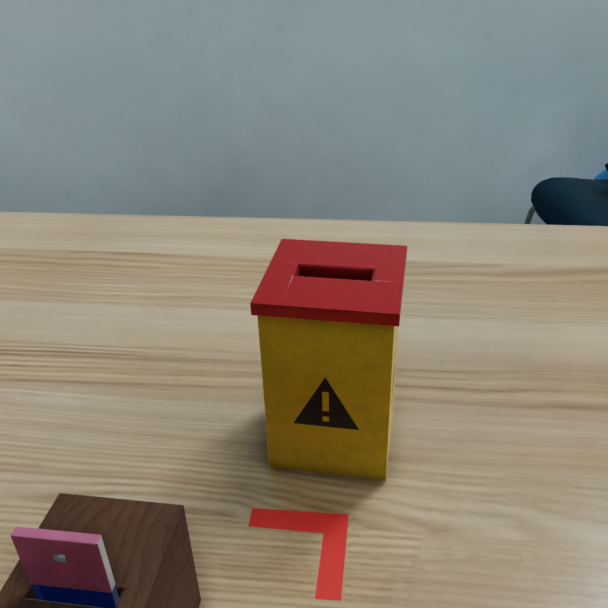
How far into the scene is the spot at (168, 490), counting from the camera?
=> ~299 millimeters
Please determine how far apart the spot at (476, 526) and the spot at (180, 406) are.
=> ~165 millimeters
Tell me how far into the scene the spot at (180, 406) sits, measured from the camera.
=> ~350 millimeters
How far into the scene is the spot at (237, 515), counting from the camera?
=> ~285 millimeters
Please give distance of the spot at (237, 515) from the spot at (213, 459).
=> ~38 millimeters
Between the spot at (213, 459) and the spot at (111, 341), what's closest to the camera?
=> the spot at (213, 459)
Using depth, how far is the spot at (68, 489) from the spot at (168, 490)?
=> ~48 millimeters
